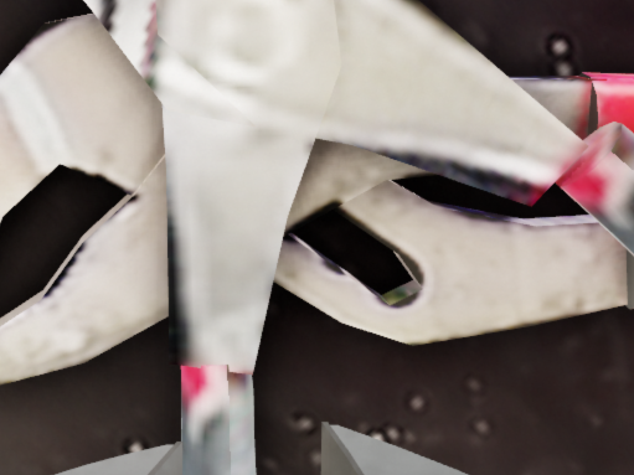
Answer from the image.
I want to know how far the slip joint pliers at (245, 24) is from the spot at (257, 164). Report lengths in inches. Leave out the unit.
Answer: 0.7
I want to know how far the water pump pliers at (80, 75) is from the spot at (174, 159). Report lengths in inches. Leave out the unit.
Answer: 0.7
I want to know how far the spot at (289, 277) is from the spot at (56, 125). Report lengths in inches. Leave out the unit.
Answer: 1.6
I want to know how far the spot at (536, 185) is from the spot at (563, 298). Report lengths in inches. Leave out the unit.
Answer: 1.0
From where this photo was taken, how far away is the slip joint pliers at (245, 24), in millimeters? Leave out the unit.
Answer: 134
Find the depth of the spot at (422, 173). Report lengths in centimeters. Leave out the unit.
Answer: 15.1
